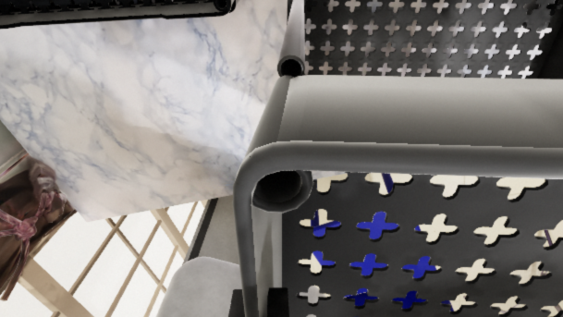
In the real scene, point [536, 308] and point [493, 294] are separated by 1 inch, point to point.
The depth at point [536, 308] is 7 inches.
Of point [486, 305] and point [562, 19], the one farther from the camera is point [562, 19].
Depth-wise, of point [474, 128] and point [493, 294], the nearer is point [474, 128].
Looking through the camera, point [30, 91] is about 21 inches away.
Judging by eye, point [33, 237] is 23 inches from the camera.
